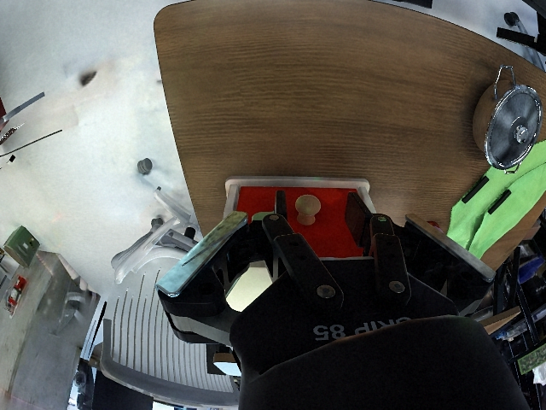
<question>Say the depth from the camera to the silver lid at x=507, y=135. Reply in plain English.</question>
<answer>That's 15.6 centimeters.</answer>
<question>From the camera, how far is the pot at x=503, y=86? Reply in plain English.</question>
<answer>Around 14.0 centimeters.</answer>
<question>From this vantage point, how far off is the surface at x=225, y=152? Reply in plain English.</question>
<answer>Approximately 22.3 centimeters.</answer>
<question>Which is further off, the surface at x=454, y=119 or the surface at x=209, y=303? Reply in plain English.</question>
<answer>The surface at x=454, y=119, it's more distant.</answer>
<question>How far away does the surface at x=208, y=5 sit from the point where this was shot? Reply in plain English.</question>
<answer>Somewhere near 13.5 centimeters.</answer>
